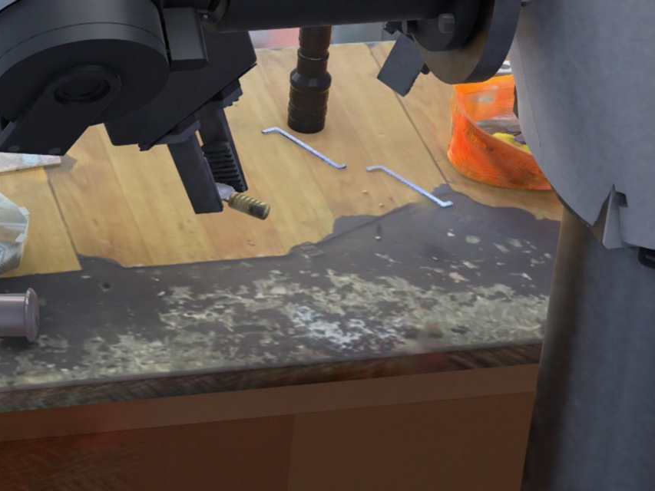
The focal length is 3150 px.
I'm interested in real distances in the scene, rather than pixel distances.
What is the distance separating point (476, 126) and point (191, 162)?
30.6cm

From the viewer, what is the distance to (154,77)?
162.3cm

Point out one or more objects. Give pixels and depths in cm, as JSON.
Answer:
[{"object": "tension wrench", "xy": [438, 201], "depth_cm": 241.8}, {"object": "silver key", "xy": [242, 199], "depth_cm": 222.6}, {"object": "black flashlight", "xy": [319, 81], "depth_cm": 246.4}, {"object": "lock cylinder", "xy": [4, 314], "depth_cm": 219.5}]

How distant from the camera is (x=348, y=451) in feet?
7.503

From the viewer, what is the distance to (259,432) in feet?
7.395

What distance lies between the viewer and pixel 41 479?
7.291 feet

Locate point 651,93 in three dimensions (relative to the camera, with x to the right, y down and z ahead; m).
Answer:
(0.174, -0.082, 1.692)

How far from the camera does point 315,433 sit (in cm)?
226.9

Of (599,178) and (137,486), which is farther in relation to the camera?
(137,486)

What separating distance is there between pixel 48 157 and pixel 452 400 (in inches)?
14.85

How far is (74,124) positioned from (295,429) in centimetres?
65.8

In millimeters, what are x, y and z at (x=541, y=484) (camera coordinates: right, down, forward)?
(132, 148, 1942)

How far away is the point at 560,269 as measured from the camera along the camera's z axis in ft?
6.161

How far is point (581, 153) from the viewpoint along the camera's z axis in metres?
1.744

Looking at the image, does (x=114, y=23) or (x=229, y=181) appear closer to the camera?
(x=114, y=23)

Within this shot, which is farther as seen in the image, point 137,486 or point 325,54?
point 325,54

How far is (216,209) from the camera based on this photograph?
2224 mm

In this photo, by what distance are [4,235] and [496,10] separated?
723 mm
